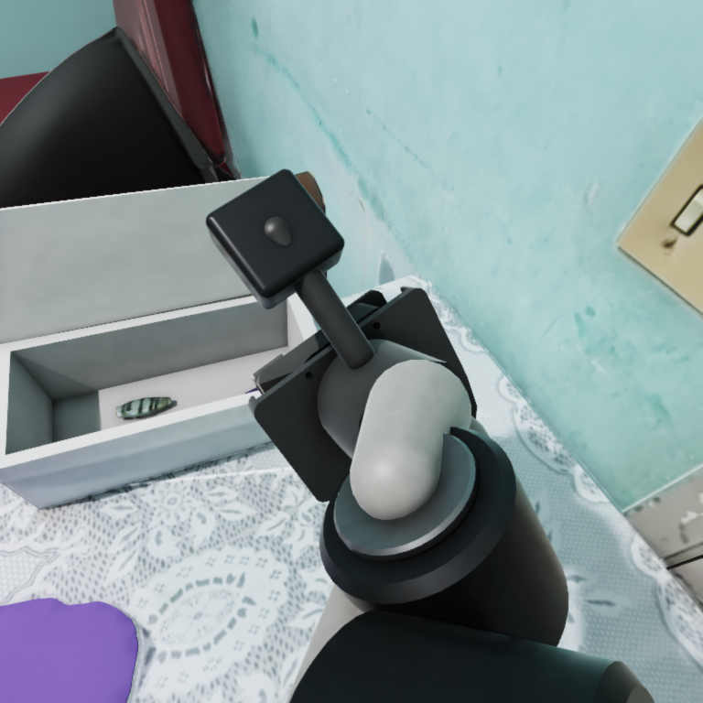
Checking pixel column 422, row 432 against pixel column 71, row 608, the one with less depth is pixel column 422, row 432.
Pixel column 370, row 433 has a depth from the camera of thirteen centimetres.
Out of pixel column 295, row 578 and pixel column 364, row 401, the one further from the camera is pixel column 295, row 578.
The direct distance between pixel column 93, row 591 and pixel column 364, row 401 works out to thirty-six centimetres.
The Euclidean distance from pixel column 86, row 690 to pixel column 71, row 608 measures six centimetres.
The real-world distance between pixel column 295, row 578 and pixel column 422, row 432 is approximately thirty-five centimetres.
